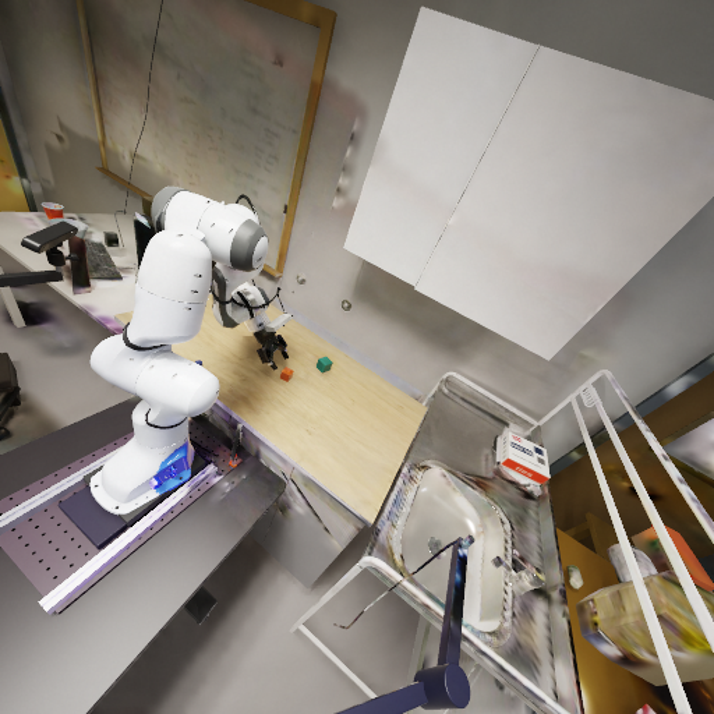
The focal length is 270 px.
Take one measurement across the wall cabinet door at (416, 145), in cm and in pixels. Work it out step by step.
True size ≈ 37.2 cm
Opposite edges: (380, 133), (476, 165)
Size in pixels = √((476 − 380)² + (165 − 133)²) = 101 px
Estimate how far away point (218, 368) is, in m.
1.040
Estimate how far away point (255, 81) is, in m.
1.399
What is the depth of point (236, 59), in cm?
139.6
